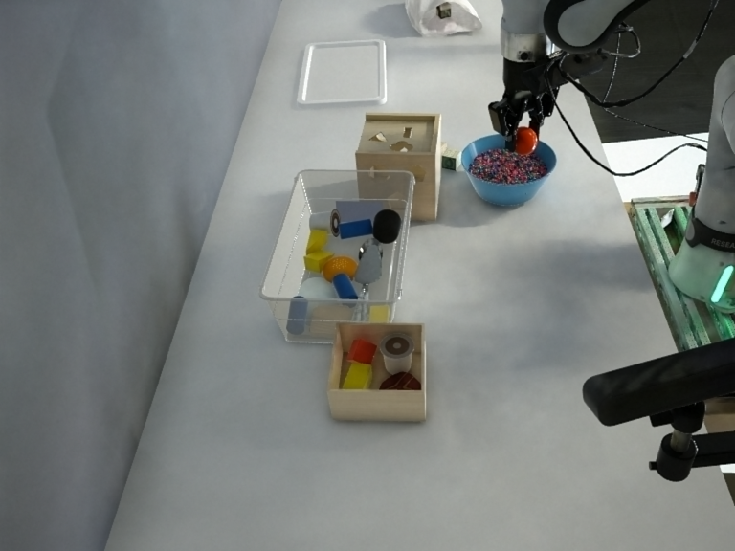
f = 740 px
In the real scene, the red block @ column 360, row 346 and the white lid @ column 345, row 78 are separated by 92.7 cm, point to point.
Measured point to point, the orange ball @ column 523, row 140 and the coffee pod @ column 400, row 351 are 48.6 cm apart.
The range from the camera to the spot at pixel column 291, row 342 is 115.3 cm.
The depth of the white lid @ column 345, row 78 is 179.5 cm.
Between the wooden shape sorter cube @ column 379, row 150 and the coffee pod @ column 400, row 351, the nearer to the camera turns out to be the coffee pod.
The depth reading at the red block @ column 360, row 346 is 107.2 cm.
